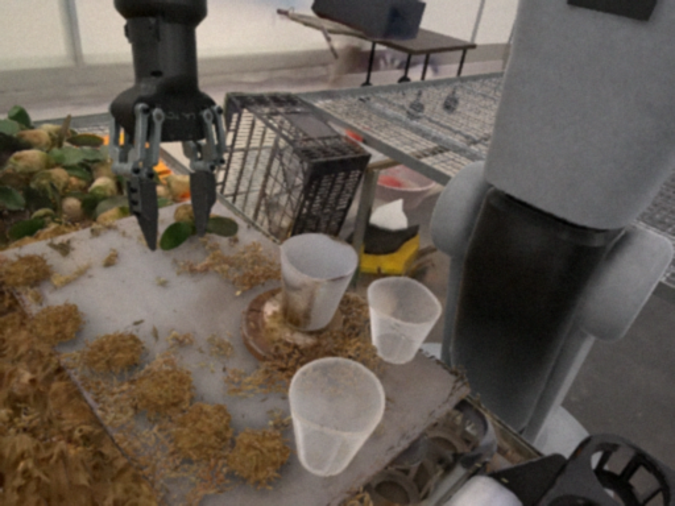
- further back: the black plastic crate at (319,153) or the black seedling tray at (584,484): The black plastic crate.
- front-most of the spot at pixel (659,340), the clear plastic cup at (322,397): The clear plastic cup at (322,397).
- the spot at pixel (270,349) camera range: 20 inches.
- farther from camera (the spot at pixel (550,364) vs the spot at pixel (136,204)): The spot at pixel (550,364).
